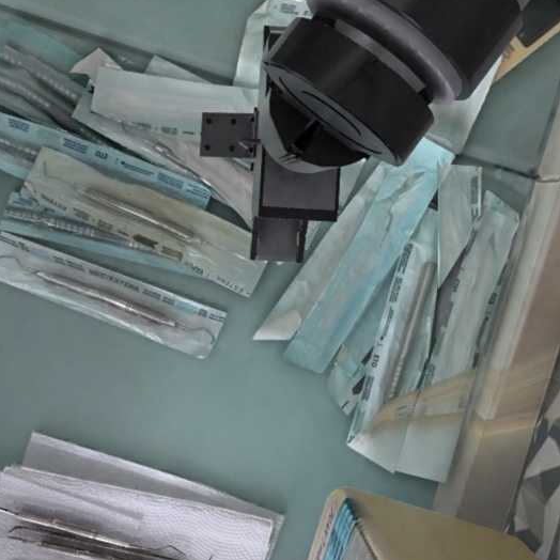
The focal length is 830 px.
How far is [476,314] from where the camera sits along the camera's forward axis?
653mm

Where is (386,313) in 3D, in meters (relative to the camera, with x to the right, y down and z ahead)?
(0.083, 0.024, 0.662)

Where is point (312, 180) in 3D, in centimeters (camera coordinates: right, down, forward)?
(1.6, -5.1, 41.1)

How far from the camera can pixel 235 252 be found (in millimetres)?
647

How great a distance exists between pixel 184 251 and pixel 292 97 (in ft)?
1.214

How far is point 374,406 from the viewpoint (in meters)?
0.668

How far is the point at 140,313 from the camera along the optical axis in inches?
25.67

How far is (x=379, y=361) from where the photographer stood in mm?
666

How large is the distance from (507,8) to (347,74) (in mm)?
53

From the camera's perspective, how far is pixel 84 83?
628 mm

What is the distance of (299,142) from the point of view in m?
0.321

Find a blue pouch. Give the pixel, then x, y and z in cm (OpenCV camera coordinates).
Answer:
[22, 145], at (-19.9, -10.5, 62.8)

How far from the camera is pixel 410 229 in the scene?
641 millimetres

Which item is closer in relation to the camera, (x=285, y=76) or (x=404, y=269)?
(x=285, y=76)

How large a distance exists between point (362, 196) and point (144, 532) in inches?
12.34

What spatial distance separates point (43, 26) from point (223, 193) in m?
0.193
